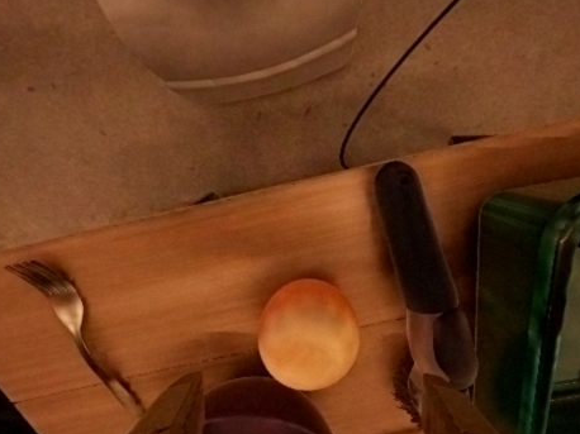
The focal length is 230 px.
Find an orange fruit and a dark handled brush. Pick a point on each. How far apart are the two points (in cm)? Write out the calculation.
Orange fruit: pixel (305, 351), depth ≈ 14.4 cm
Dark handled brush: pixel (426, 311), depth ≈ 15.2 cm
Offset across the image ≈ 8.3 cm
Depth offset = 15.2 − 14.4 = 0.8 cm
Straight-line distance = √(offset across the image² + depth offset²) = √(8.3² + 0.8²) = 8.3 cm
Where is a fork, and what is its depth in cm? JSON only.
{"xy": [72, 311], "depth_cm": 18.9}
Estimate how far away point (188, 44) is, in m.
0.327
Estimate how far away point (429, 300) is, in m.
0.151
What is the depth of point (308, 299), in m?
0.151
